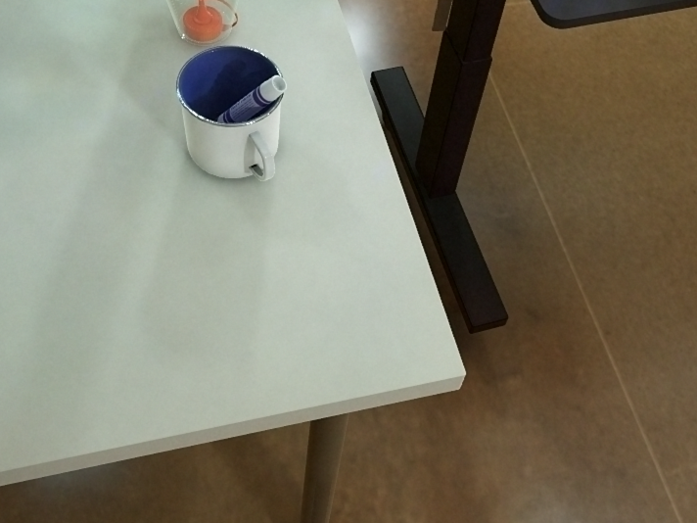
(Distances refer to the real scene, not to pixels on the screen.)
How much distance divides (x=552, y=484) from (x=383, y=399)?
80.2 cm

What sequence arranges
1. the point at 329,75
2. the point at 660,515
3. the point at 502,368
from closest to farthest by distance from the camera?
the point at 329,75 → the point at 660,515 → the point at 502,368

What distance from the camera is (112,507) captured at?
4.851 ft

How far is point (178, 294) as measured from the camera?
0.86m

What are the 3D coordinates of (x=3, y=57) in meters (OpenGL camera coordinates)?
(-0.351, 0.208, -0.992)

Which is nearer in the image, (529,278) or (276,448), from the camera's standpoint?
(276,448)

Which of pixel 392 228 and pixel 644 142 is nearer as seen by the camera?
pixel 392 228

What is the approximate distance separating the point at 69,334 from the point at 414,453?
0.84m

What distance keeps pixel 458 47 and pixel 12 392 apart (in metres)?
0.86

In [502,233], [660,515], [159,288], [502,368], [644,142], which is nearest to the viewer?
[159,288]

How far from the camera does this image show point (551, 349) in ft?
5.49

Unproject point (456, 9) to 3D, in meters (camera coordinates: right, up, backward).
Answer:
(0.155, 0.362, -1.390)

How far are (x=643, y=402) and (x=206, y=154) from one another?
3.351 ft

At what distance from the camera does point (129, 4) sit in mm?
1044

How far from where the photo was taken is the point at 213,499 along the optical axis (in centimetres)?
149.6

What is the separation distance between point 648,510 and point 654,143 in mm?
758

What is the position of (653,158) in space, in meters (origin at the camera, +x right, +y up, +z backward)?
(0.604, 0.204, -1.912)

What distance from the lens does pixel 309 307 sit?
86.5cm

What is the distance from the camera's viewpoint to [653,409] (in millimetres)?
1627

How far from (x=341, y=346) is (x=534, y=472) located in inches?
32.10

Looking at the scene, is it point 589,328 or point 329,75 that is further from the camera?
point 589,328

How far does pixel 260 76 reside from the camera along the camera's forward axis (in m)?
0.92

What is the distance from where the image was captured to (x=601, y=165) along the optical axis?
189.4cm
